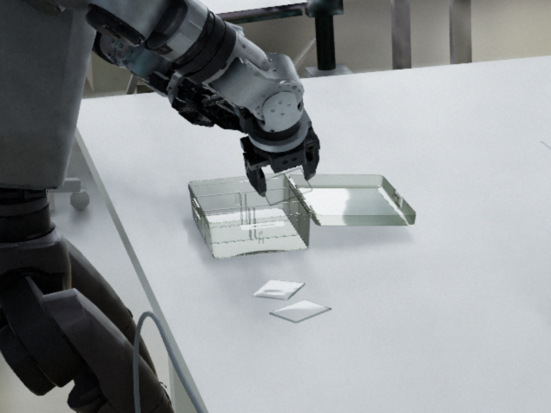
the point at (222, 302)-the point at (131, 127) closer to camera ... the point at (222, 302)
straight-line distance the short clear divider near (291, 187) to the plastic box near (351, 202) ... 0.14 metres
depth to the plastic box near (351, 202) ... 2.11 metres
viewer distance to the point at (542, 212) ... 2.11 metres
